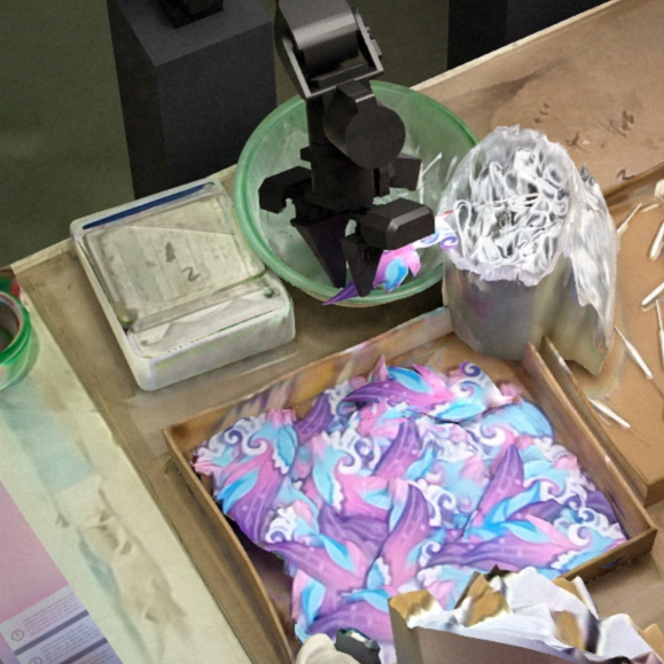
the spot at (x=299, y=607) distance from viewpoint ... 2.40 metres
the spot at (x=579, y=2) distance from viewpoint ... 2.95 metres
the spot at (x=557, y=442) distance from viewpoint ... 2.53 metres
the spot at (x=2, y=661) distance from viewpoint ... 2.29 metres
the spot at (x=508, y=573) distance from viewpoint ... 2.16 metres
the spot at (x=354, y=342) distance from viewpoint ... 2.61 metres
the spot at (x=409, y=504) observed depth ... 2.47 metres
